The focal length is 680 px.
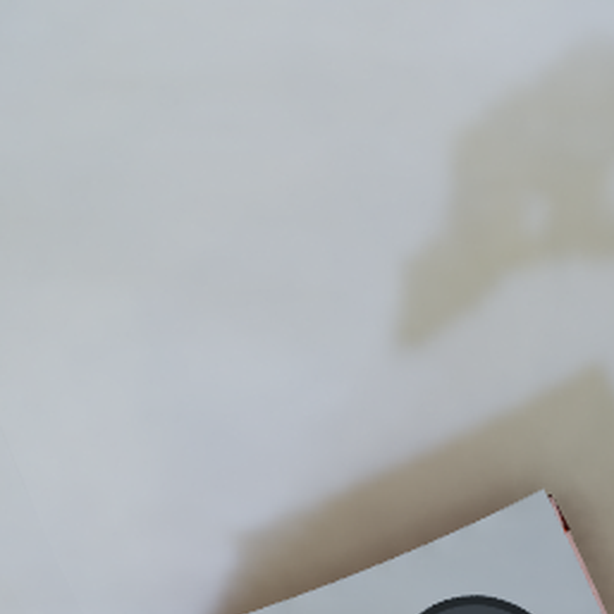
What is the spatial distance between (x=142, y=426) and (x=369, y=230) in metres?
0.099

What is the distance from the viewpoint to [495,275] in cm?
19.3

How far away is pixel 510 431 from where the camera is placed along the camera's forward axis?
18.2 centimetres

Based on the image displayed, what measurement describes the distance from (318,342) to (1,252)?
5.71 inches

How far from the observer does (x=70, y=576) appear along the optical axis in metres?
0.217

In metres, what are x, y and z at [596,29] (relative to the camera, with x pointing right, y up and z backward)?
(0.097, 0.090, -0.197)

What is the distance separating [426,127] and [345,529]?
127 mm

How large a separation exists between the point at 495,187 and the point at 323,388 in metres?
0.080

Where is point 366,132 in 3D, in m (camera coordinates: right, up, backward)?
(0.020, 0.057, -0.217)

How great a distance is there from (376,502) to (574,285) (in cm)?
8.5

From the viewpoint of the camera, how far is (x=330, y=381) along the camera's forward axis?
0.203 metres

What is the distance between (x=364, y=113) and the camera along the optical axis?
21.9 centimetres

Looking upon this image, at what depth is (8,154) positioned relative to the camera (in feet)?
0.894

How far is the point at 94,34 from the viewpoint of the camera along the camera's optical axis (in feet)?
0.890

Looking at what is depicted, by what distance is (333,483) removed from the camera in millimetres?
196

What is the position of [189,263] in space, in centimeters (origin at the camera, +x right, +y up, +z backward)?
(-4.0, 1.5, -22.8)

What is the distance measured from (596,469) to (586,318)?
42 millimetres

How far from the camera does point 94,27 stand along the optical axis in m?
0.273
